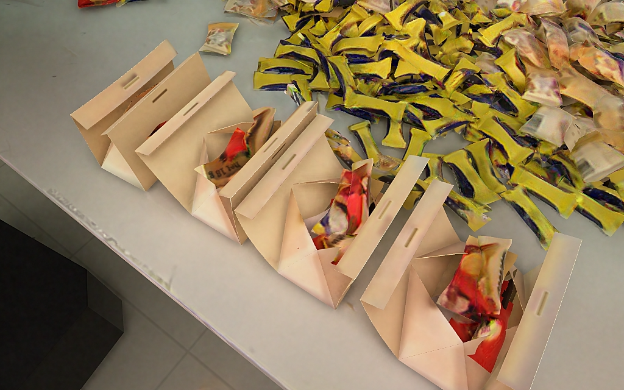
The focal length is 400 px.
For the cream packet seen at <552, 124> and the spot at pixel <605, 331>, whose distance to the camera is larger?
cream packet seen at <552, 124>
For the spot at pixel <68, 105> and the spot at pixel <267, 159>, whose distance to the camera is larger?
spot at pixel <68, 105>
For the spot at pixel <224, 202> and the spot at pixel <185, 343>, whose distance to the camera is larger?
spot at pixel <185, 343>
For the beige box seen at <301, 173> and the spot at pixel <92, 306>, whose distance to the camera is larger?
spot at pixel <92, 306>
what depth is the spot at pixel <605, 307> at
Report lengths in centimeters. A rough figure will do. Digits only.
35
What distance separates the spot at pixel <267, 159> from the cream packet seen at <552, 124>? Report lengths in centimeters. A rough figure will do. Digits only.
30
